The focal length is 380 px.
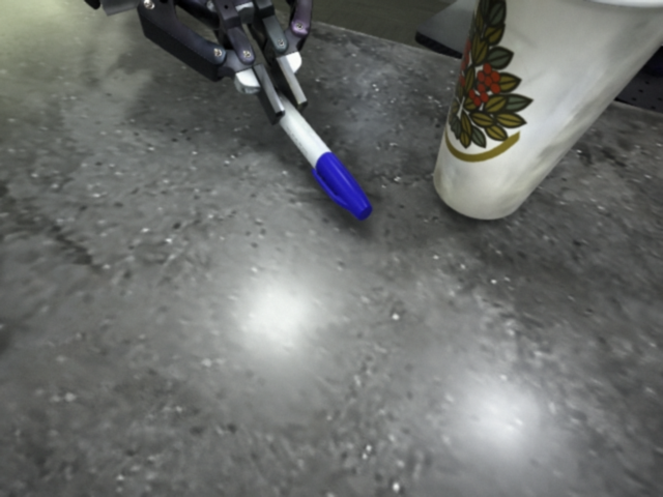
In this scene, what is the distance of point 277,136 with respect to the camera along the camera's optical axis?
30.4cm

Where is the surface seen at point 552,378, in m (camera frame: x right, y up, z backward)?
(0.122, -0.071, -0.206)

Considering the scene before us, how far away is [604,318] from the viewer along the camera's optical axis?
22.6cm

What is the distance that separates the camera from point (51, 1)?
408 mm

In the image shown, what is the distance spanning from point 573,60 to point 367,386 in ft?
0.584

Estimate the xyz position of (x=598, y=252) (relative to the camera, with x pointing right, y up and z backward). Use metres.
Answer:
(0.178, -0.002, -0.251)

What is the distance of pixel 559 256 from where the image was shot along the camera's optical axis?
249 millimetres

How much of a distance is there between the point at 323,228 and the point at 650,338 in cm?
20.6

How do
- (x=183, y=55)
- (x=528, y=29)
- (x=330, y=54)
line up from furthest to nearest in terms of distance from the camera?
1. (x=330, y=54)
2. (x=183, y=55)
3. (x=528, y=29)

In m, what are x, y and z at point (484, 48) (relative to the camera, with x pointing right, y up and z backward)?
(0.072, 0.094, -0.176)

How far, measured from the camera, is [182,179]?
0.277 meters

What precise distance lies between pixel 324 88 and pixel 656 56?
1.845 ft

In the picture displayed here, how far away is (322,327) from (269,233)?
0.075 meters

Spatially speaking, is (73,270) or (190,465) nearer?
(190,465)

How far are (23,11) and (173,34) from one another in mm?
296

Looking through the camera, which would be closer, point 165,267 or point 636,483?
point 636,483

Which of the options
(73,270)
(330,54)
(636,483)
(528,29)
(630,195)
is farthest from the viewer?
(330,54)

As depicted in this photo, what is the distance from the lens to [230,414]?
7.62 inches

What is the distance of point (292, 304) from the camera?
22.6 cm

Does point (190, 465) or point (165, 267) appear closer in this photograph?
point (190, 465)

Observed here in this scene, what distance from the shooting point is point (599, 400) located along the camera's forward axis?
0.201 meters

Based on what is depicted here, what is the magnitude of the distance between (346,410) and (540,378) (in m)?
0.108

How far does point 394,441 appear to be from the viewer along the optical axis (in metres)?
0.188
